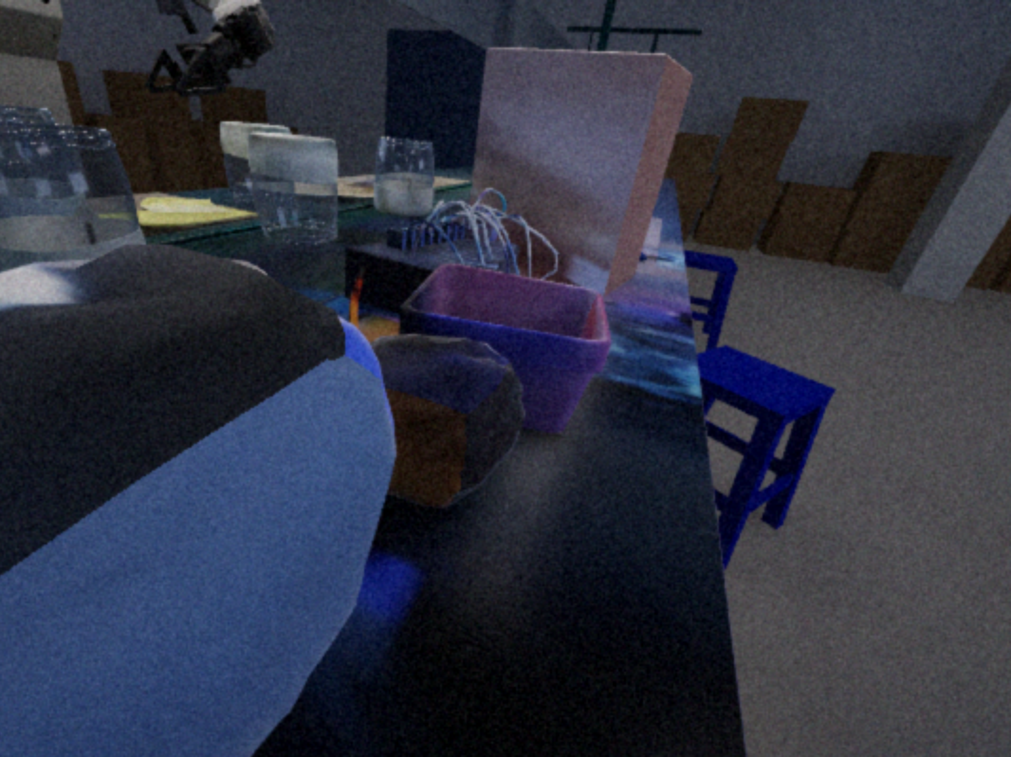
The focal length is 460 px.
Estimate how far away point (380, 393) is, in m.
0.155
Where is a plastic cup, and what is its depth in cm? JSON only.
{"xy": [287, 166], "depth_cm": 82.0}
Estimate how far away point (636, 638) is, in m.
0.242
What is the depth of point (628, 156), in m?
0.673
